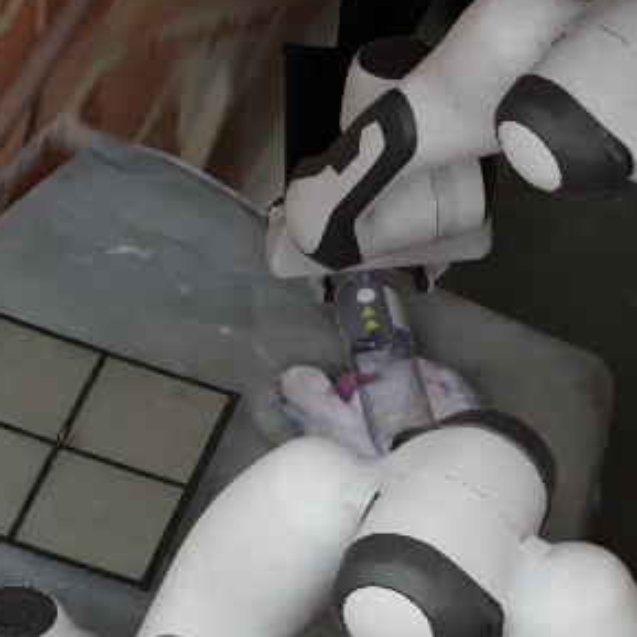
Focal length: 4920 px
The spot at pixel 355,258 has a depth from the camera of 4.19 m.
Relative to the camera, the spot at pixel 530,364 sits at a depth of 4.54 m.
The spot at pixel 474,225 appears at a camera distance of 4.23 m.
